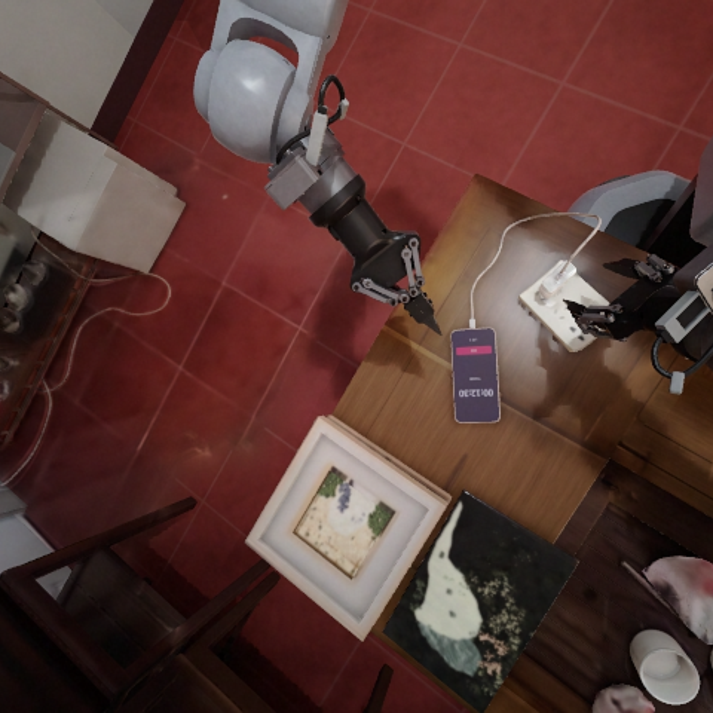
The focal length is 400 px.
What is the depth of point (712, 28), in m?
1.25
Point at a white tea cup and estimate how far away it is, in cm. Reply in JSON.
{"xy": [652, 645], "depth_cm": 59.9}
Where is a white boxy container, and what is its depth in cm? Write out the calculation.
Location: (60, 174)
Edges: (67, 247), (118, 152)
Apparent span = sqrt((118 - 67)^2 + (247 - 152)^2) = 108 px
Physical span: about 38.6 cm
Depth = focal length * physical span / apparent span = 400 * 38.6 / 108 = 143.0 cm
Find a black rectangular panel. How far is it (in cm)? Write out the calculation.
Location: (505, 583)
Edges: (430, 671), (522, 524)
Apparent span = sqrt((522 - 430)^2 + (671 - 524)^2) = 173 px
Physical span: about 29.0 cm
Depth = focal length * physical span / apparent span = 400 * 29.0 / 173 = 67.1 cm
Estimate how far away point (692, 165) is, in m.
1.25
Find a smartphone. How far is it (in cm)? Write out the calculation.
Location: (483, 376)
Edges: (472, 328), (477, 423)
Apparent span = sqrt((477 - 472)^2 + (423 - 328)^2) = 95 px
Physical span: about 16.0 cm
Depth = focal length * physical span / apparent span = 400 * 16.0 / 95 = 67.4 cm
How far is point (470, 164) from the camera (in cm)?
141.5
